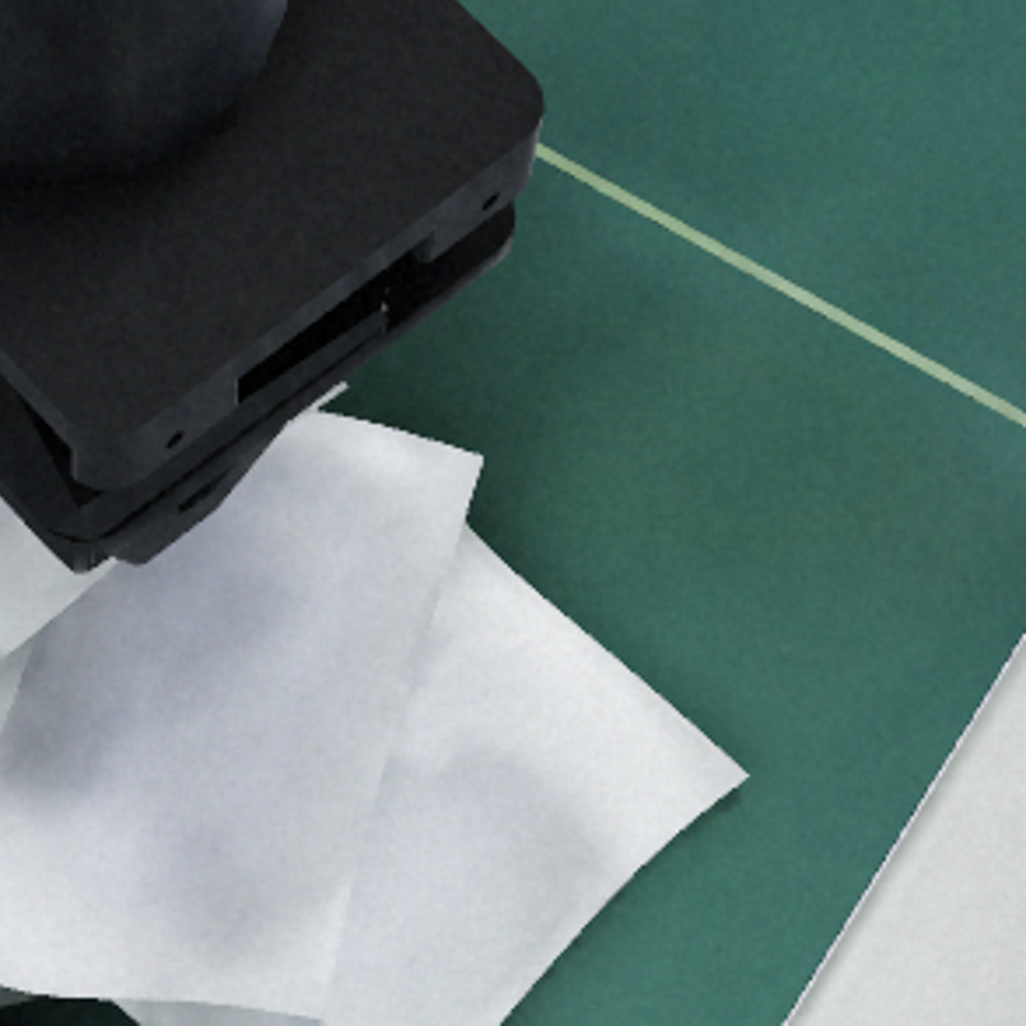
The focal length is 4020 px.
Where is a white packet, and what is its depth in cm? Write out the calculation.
Location: (229, 856)
Endpoints: (28, 659), (384, 760)
Apparent size = √((384 − 28)² + (760 − 659)²) = 370 px
Actual size ≈ 5.2 cm
Depth = focal length × actual size / apparent size = 4020 × 5.2 / 370 = 56.5 cm
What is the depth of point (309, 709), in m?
0.560
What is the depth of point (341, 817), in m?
0.560
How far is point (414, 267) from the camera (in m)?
0.454
